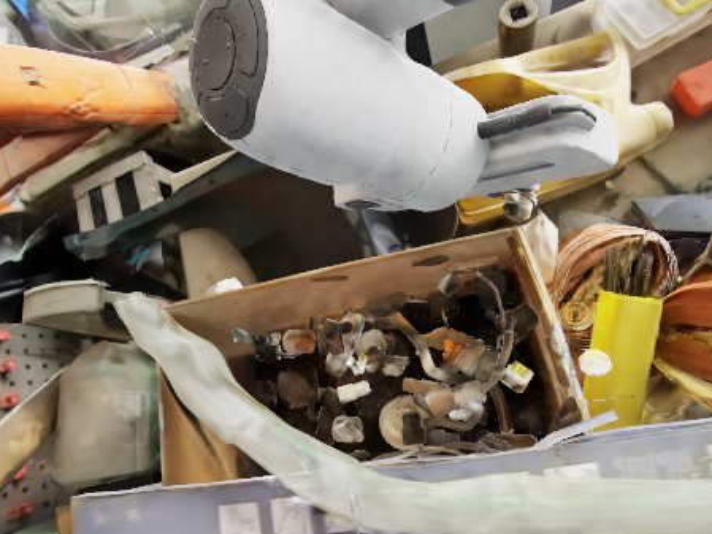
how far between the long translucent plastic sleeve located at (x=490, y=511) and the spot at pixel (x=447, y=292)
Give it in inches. approximately 10 in
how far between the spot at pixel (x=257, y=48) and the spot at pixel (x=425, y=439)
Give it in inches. approximately 16 in
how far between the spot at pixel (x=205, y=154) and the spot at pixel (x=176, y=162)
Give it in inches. approximately 3 in
